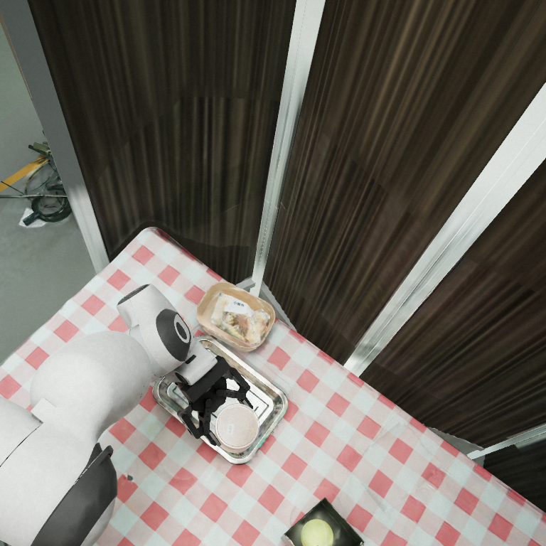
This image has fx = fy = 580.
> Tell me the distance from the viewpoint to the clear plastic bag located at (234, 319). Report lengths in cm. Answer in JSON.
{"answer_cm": 125.3}
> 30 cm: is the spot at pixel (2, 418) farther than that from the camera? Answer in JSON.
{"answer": true}
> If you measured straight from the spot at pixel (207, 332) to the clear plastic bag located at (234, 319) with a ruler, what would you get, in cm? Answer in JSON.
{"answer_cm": 8.1}
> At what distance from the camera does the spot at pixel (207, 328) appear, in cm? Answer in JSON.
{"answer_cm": 124.2}
